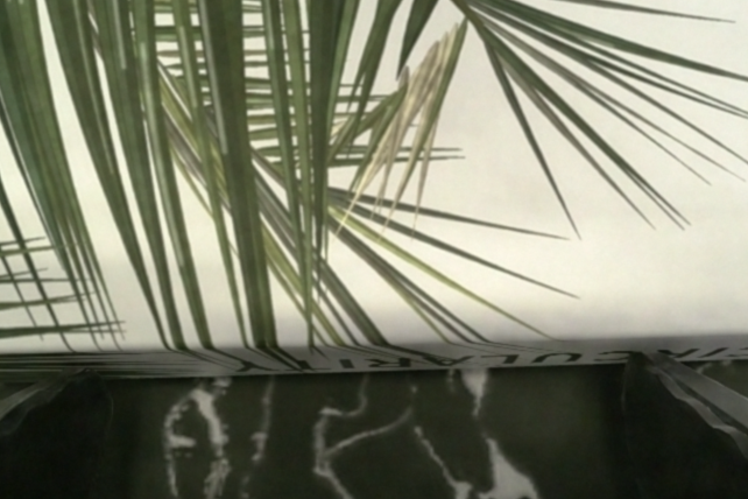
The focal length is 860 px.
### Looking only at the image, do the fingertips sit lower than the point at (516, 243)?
yes

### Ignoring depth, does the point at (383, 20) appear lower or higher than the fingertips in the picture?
higher

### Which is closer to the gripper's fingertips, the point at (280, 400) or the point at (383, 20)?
the point at (280, 400)

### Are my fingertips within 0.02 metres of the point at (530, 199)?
no

